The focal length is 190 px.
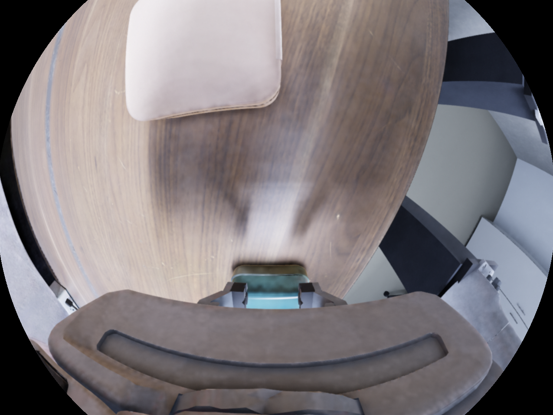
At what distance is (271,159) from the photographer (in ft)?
0.497

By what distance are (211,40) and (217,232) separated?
6.33 inches

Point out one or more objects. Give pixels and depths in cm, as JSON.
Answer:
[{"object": "box", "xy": [251, 268], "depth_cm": 19.2}]

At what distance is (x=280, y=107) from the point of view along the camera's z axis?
0.132 m

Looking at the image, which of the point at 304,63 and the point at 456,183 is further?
the point at 456,183

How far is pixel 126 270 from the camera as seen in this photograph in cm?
21.6

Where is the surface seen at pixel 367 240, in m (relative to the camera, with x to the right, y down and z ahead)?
(0.097, 0.035, 0.189)

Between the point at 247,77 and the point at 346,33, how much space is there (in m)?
0.103

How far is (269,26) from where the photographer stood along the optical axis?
68mm

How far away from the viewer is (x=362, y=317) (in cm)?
7.5

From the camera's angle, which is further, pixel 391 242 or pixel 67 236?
pixel 391 242

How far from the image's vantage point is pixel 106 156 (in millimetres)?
142

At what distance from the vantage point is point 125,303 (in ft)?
0.236

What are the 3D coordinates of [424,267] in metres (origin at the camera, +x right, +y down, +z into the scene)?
(0.319, 0.129, 0.316)

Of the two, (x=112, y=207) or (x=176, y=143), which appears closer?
(x=176, y=143)

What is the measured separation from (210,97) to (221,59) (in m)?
0.022

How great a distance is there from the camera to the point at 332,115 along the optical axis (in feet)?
0.442

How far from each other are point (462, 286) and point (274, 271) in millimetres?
355
